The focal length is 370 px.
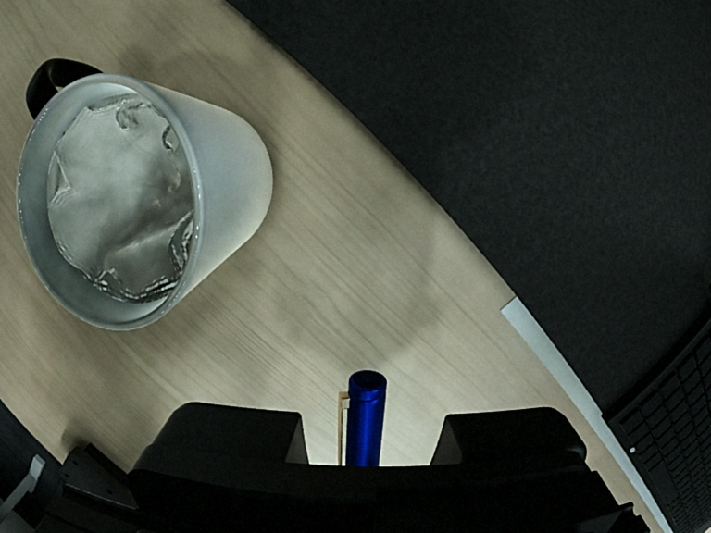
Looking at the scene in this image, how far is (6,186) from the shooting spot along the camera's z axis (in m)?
0.18

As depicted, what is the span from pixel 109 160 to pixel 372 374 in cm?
12.8

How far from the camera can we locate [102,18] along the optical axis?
149mm

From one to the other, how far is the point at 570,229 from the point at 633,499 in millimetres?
321

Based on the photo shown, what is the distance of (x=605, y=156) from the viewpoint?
15.9cm

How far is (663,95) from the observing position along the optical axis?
145 millimetres

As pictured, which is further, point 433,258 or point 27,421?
point 27,421

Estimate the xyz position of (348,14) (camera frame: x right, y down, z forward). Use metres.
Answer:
(-0.003, -0.119, 0.146)

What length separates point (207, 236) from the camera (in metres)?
0.10

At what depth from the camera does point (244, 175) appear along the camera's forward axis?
12.8 centimetres

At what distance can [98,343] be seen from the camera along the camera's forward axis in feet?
0.69

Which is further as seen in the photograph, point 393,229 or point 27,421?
point 27,421

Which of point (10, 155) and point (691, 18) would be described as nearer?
point (691, 18)

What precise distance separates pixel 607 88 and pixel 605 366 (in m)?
0.17

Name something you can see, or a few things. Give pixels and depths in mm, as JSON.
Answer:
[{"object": "white mug", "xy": [218, 183], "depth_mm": 102}]

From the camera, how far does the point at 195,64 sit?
15.9 cm

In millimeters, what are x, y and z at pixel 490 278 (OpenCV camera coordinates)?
(71, 6, 187)

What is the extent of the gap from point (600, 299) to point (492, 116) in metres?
0.12
